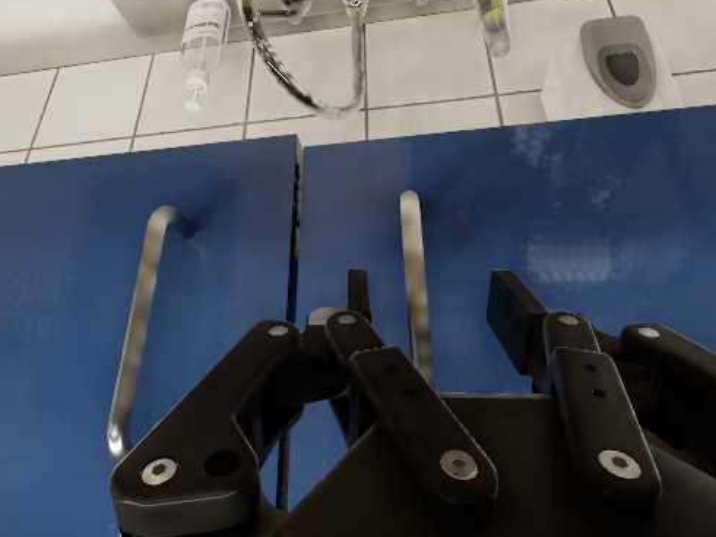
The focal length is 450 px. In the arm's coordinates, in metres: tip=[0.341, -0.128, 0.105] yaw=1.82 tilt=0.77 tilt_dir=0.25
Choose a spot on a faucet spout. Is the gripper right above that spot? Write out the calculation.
Faucet spout: at (260, 38)
Spot straight below the gripper: (418, 200)
Error right in the picture: about -0.122 m
Error up in the picture: about -0.182 m (as if seen from straight overhead; perspective puts the point's pixel above the landing spot)
Picture right, in the arm's axes = (cos(yaw), sin(yaw)) = (cos(1.82), sin(1.82)) = (-0.247, 0.969)
Picture up, in the arm's axes = (-sin(yaw), cos(yaw)) = (-0.969, -0.247)
Move = error right * picture right + error up * picture up = -0.122 * (-0.247, 0.969) + (-0.182) * (-0.969, -0.247) = (0.206, -0.073) m
New position = tip + move = (0.341, -0.128) + (0.206, -0.073) = (0.547, -0.201) m
Length of the move = sqrt(0.206^2 + (-0.073)^2) = 0.219 m
Lined up (within 0.02 m)? 0.219 >= 0.02, so no
